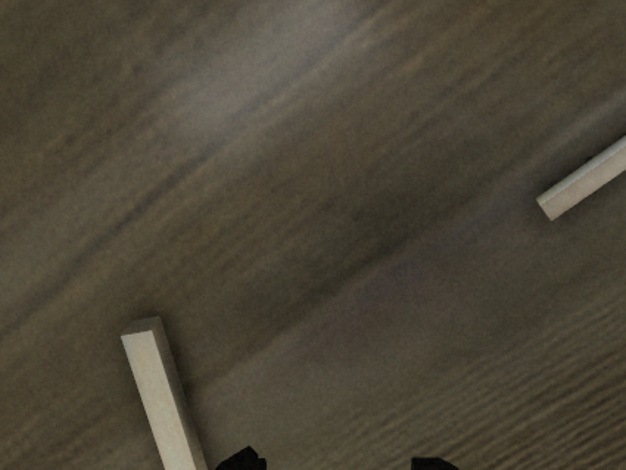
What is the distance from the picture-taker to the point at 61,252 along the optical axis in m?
0.231

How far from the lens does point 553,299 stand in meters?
0.227

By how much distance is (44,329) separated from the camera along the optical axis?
0.788ft

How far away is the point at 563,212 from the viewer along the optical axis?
217 mm

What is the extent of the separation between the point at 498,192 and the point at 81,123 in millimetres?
125

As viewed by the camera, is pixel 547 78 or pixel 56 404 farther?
pixel 56 404

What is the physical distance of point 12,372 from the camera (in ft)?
0.808

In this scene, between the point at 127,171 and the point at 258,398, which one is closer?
the point at 127,171

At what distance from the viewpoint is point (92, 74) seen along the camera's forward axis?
0.211 metres

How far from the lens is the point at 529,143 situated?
210mm

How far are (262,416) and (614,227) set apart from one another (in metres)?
0.130

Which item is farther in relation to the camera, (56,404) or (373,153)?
(56,404)

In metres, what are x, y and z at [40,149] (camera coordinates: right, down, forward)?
(-0.080, -0.025, 0.220)

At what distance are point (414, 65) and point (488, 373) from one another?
104 mm

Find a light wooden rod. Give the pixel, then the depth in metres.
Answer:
(603, 173), 0.203 metres

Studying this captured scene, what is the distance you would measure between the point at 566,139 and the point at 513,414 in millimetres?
96

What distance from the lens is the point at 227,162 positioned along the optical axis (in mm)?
218

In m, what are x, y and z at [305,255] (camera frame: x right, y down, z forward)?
(-0.002, 0.006, 0.226)
